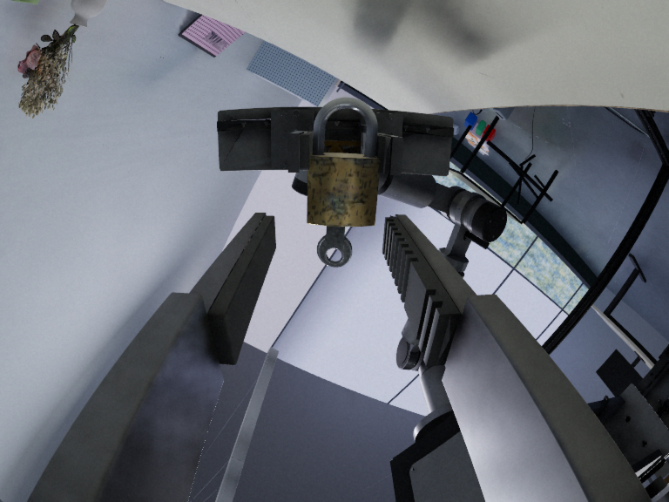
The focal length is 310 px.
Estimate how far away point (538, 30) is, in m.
0.11
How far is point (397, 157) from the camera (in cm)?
9.3
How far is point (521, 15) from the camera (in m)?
0.11
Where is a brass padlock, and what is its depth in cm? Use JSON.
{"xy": [338, 197], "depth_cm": 9.9}
